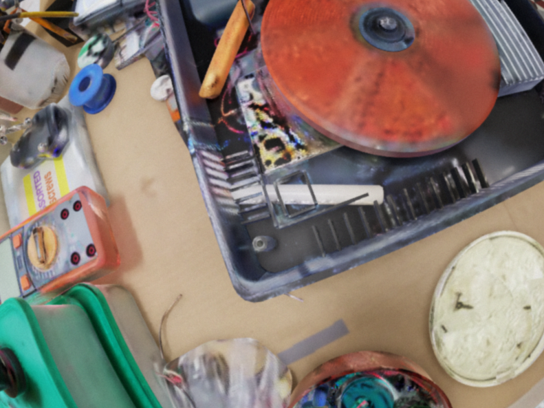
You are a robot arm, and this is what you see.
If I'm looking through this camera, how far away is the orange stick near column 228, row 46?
roughly 8 inches
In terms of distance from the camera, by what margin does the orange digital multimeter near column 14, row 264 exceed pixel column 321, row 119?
roughly 3 inches
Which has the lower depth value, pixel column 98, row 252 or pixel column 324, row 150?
pixel column 324, row 150
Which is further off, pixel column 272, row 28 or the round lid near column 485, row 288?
the round lid near column 485, row 288
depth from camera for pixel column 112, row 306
roughly 10 inches
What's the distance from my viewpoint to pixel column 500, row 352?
roughly 8 inches
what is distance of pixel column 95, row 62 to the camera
roughly 13 inches
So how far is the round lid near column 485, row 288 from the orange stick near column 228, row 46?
roughly 12 inches
